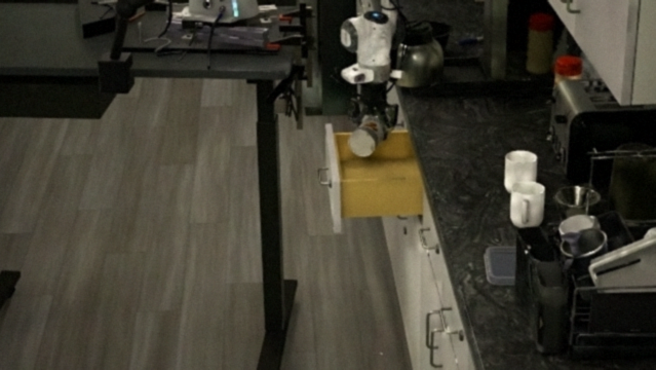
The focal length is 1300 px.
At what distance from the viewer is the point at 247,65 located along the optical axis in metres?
3.558

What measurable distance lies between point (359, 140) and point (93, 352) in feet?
4.157

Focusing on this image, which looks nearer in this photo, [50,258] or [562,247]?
[562,247]

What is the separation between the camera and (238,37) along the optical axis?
368.0cm

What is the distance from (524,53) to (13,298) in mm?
1996

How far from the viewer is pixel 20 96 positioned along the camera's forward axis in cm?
367.0

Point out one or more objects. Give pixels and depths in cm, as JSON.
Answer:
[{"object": "door", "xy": [611, 40], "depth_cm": 255.4}, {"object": "white mug", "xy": [526, 196], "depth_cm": 299.4}, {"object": "cutlery caddy", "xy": [551, 298], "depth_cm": 248.1}]

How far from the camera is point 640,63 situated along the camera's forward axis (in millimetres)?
2471

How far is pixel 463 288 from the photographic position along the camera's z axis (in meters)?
2.792

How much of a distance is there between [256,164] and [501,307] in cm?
290.5

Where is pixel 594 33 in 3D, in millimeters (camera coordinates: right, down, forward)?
(552, -313, 2680)

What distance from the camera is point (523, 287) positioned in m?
2.688

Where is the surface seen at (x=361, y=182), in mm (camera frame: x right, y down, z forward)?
(91, -7, 3467)

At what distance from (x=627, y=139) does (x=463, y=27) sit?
51.22 inches

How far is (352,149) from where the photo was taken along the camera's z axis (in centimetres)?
356.5

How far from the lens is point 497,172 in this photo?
130.97 inches

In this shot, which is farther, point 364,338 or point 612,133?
point 364,338

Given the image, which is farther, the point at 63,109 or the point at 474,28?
the point at 474,28
